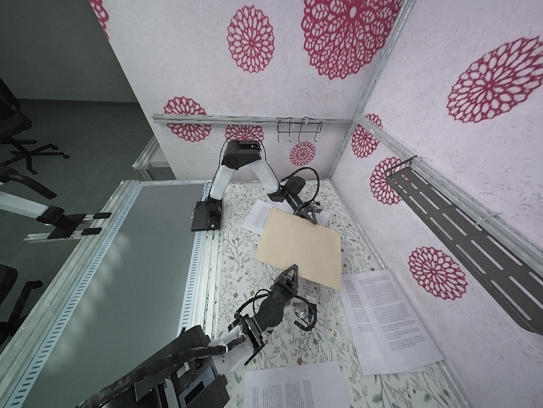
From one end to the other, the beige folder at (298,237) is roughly 31.1 centimeters.
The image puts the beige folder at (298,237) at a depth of 60.2 centimeters.
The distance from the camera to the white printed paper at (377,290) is 64.7 centimeters.
